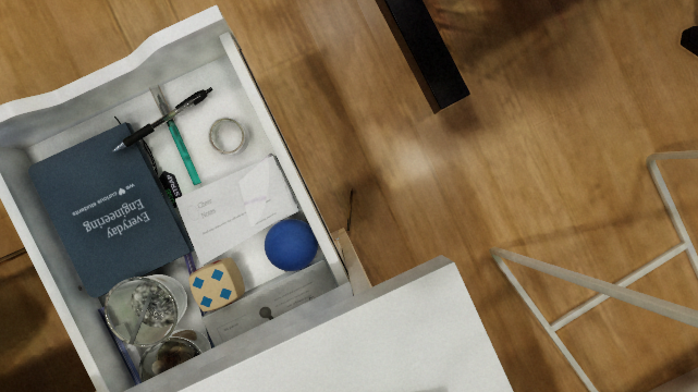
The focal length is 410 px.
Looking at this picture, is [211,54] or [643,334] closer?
[211,54]

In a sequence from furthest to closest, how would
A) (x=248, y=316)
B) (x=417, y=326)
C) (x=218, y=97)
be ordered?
(x=218, y=97) → (x=248, y=316) → (x=417, y=326)

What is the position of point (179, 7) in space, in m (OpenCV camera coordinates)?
(-0.421, -0.467, 1.020)

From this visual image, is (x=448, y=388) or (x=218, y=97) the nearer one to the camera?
(x=448, y=388)

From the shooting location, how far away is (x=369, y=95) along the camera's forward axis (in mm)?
1046

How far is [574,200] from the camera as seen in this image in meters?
1.076

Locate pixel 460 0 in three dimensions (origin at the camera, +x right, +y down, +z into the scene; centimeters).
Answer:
(28.0, -49.5, 105.4)

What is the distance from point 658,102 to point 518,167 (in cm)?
40.2

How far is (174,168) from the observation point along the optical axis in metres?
0.536

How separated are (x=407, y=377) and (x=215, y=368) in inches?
5.61

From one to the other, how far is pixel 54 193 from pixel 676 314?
2.570 feet

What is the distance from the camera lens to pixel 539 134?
1069mm

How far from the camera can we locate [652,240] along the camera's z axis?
3.569 ft

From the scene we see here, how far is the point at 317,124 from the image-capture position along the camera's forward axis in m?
1.041

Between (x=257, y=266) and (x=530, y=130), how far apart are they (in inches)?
32.66

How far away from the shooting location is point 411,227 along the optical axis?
1.056 metres

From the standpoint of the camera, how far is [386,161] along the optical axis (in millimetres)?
1051
